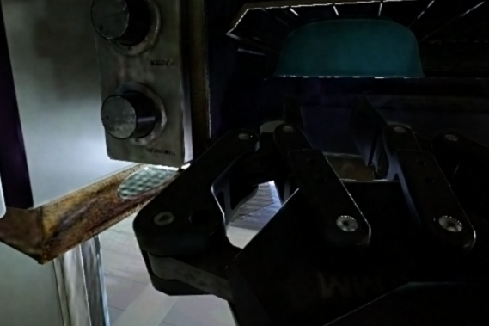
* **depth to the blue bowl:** 7.9 inches
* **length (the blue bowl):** 3.7 inches
